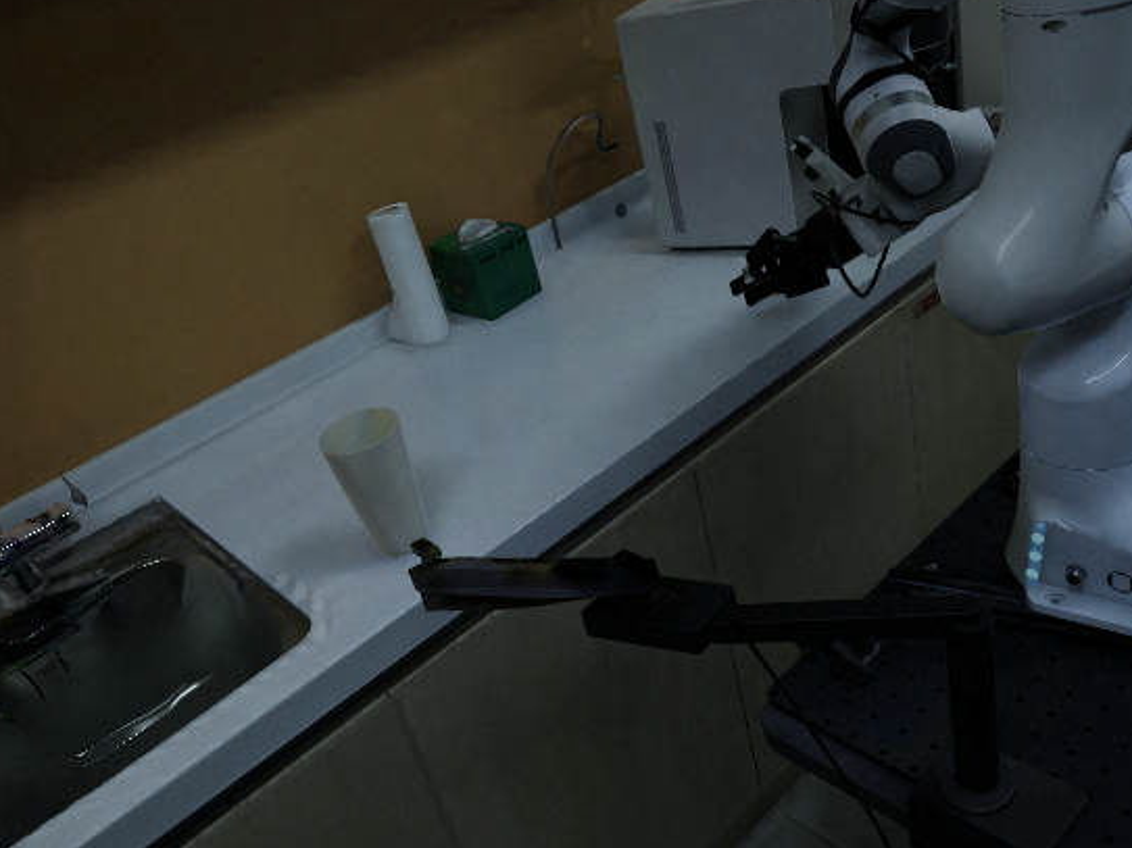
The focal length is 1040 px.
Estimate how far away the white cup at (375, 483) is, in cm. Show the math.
True span ≈ 16.3 cm
Edge pixels: (352, 412), (400, 555)
Span in pixels = √((400 - 352)² + (555 - 412)²) = 151 px
Depth = focal length × true span / span in pixels = 1040 × 16.3 / 151 = 112.3 cm
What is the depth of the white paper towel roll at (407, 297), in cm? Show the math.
True span ≈ 22.0 cm
Edge pixels: (378, 210), (424, 347)
Span in pixels = √((424 - 378)² + (347 - 210)²) = 145 px
Depth = focal length × true span / span in pixels = 1040 × 22.0 / 145 = 157.8 cm
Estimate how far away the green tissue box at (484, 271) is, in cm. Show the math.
True span ≈ 15.7 cm
Edge pixels: (439, 285), (533, 257)
Span in pixels = √((533 - 439)² + (285 - 257)²) = 98 px
Depth = focal length × true span / span in pixels = 1040 × 15.7 / 98 = 166.6 cm
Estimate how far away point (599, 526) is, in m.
1.26
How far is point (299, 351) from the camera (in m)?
1.57
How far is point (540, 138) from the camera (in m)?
1.80
